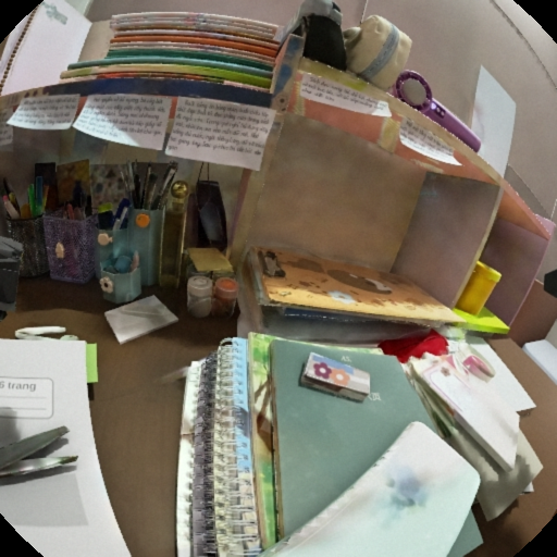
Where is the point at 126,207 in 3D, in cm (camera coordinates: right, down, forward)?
(-20.2, -9.5, 28.3)

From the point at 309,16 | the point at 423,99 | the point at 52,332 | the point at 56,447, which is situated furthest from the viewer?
the point at 423,99

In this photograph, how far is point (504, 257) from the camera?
551 millimetres

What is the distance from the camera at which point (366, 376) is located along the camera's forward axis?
187mm

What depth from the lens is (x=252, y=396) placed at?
165mm

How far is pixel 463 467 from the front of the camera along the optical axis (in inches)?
4.08

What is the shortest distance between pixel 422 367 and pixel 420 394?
0.042 m

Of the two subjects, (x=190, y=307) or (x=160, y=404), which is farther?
(x=190, y=307)

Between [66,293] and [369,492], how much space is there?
15.58 inches

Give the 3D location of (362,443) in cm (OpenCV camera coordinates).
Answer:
(5.7, 11.2, 13.9)

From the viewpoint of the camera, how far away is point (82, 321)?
0.234 metres

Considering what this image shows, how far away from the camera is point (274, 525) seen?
8.5 centimetres

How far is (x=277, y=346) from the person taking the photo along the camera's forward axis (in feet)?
0.694

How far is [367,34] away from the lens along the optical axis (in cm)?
16.7

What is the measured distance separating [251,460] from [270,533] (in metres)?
0.049

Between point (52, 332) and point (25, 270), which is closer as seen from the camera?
point (52, 332)

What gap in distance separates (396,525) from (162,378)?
0.734 ft

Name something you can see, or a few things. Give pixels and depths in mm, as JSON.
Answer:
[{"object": "tan clipboard", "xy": [349, 292], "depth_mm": 326}, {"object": "orange-lidded jar", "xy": [218, 309], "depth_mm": 315}, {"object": "scissors", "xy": [45, 437], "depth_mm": 80}, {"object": "blue spiral notebook", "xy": [254, 529], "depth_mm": 84}, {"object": "dark mesh pencil holder", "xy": [38, 274], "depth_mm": 263}]
